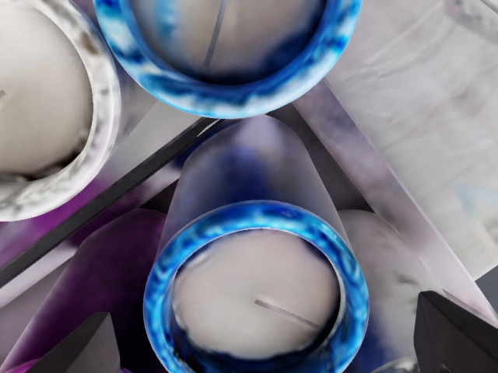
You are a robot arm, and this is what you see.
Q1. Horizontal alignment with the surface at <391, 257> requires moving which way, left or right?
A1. Right.

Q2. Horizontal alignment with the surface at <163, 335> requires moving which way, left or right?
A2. Left.

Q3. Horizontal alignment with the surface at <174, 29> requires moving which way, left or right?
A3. Left.

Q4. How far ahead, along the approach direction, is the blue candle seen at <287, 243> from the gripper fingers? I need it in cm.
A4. Approximately 1.9 cm.

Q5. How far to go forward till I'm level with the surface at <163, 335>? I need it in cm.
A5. Approximately 0.9 cm.

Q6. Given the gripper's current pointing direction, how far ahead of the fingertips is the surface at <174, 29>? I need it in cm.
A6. Approximately 3.0 cm.

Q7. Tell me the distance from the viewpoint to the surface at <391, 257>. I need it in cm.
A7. Approximately 18.7 cm.

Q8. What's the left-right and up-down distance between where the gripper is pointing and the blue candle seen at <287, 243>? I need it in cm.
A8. 0.6 cm to the right, 0.7 cm up.

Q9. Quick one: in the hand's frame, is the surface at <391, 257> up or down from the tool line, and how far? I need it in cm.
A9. 3.1 cm down.

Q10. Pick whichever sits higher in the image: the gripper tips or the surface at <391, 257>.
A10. The surface at <391, 257>.

